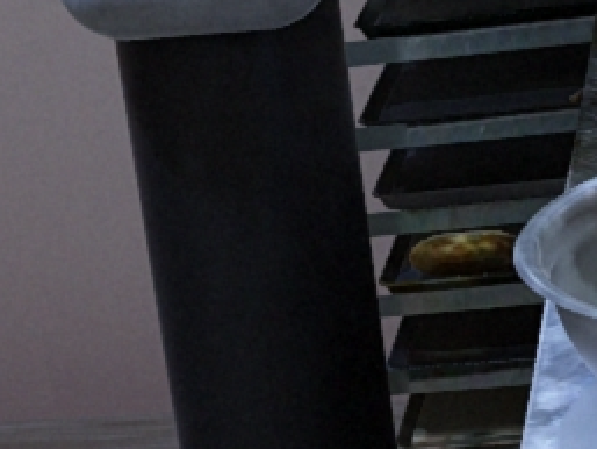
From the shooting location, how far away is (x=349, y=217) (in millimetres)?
1484

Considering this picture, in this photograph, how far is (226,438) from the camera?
4.937 feet

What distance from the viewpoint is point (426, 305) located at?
2.275 m

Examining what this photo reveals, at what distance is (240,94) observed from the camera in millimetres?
1427

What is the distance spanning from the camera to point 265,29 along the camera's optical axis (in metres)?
1.392

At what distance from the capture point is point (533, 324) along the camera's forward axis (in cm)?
241.2

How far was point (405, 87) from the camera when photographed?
2.378 m

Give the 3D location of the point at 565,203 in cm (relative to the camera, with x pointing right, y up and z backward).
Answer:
(12.3, 1.0, -119.3)

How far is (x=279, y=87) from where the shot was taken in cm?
143.2

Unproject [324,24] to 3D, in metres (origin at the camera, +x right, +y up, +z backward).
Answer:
(0.014, 0.111, -1.445)

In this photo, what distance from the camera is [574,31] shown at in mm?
2166
